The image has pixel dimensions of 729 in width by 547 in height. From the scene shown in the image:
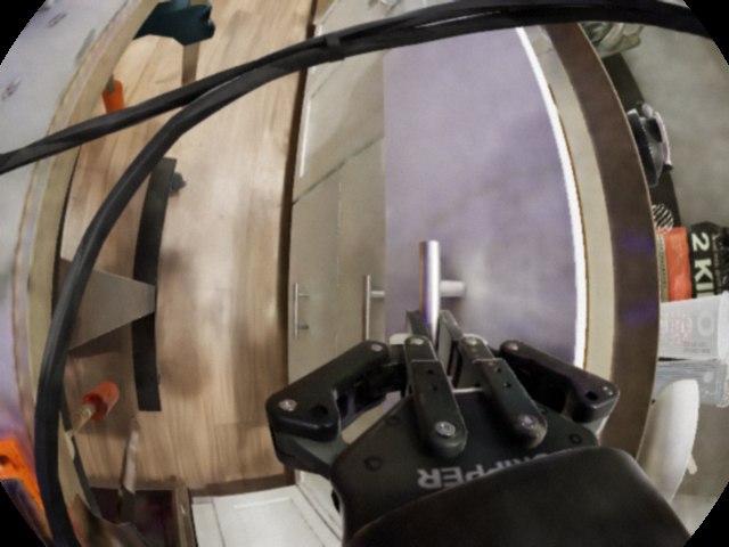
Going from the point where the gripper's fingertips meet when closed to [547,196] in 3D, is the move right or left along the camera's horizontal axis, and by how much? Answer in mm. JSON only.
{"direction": "right", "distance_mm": 60}

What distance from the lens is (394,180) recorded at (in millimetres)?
241

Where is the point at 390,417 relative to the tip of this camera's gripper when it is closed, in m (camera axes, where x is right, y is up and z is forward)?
(-0.029, -0.012, -0.088)

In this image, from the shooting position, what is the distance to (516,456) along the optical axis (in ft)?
0.195

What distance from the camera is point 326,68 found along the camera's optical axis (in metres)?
0.719

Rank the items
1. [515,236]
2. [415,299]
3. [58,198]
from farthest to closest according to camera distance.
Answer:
[415,299] > [515,236] > [58,198]

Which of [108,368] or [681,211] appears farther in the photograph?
[108,368]

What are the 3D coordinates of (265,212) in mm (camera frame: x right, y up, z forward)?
(-327, 202, 909)

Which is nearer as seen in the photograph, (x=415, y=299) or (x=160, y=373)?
(x=415, y=299)

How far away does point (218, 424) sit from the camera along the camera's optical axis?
29.90 inches

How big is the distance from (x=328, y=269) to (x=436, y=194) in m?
0.416

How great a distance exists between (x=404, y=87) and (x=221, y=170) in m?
0.797

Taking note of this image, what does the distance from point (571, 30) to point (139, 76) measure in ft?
3.952

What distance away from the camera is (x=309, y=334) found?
2.175 feet

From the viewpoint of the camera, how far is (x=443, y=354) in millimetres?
142

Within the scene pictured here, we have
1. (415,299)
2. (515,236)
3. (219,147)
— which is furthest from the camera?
(219,147)

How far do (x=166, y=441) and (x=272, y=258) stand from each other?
28.10 inches

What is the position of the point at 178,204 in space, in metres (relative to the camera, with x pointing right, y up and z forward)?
(-0.574, 0.212, 0.747)

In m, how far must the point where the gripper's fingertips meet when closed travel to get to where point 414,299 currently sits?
0.048

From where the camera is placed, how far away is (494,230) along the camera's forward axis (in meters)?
0.158

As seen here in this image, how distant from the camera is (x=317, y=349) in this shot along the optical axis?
2.040ft

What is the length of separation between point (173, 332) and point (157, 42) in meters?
1.091

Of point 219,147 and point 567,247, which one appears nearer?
point 567,247

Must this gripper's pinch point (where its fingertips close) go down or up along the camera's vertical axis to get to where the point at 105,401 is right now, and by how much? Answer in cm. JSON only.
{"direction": "down", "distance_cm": 6.4}

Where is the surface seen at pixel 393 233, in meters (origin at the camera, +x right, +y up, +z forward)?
(0.024, 0.034, 0.239)

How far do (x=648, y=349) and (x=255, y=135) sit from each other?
1109 mm

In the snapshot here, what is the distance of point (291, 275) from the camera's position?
0.793 m
